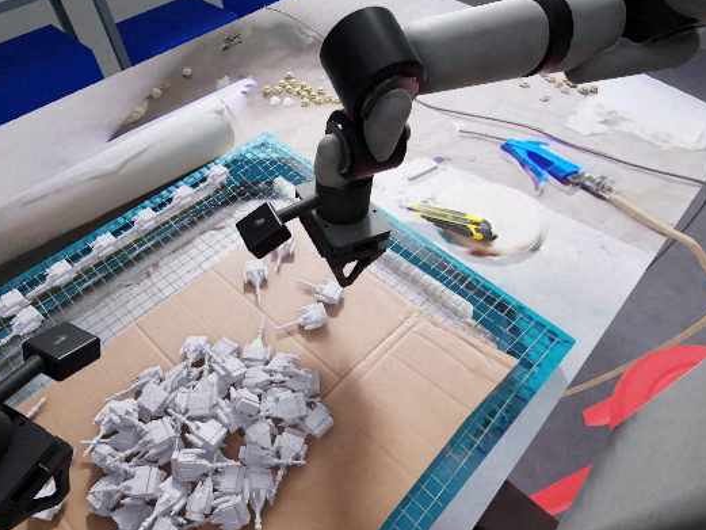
* **distance camera to the point at column 57, row 483:** 369 millimetres
* **the point at column 339, row 457 range from camera:** 474 millimetres
* **the white round disc near column 497, row 199 z distance from camera:** 791 millimetres
* **more remote of the point at column 84, row 462 and the point at column 390, row 149:** the point at column 84, row 462
* **range to the point at column 4, row 259:** 623 millimetres
* **the point at column 488, row 424 depth:** 506 millimetres
* **the point at column 522, row 164 observed depth:** 860 millimetres
